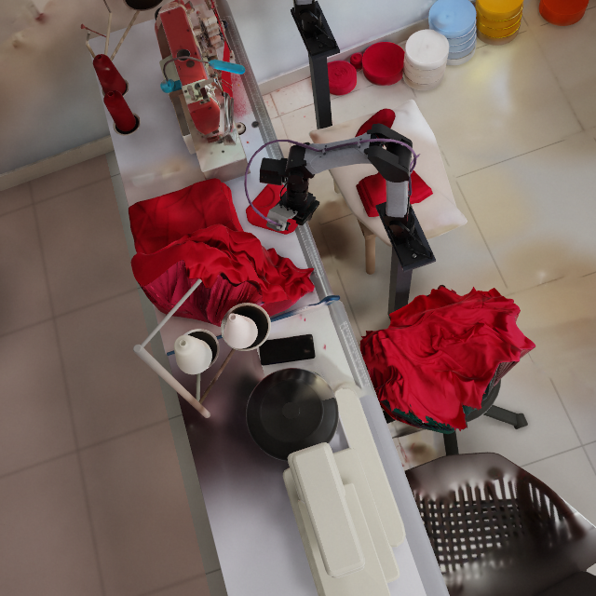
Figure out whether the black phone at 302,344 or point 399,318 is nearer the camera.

the black phone at 302,344

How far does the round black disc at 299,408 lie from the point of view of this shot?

1.82 meters

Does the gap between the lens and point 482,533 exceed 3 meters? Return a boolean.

false

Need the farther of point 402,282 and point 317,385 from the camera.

point 402,282

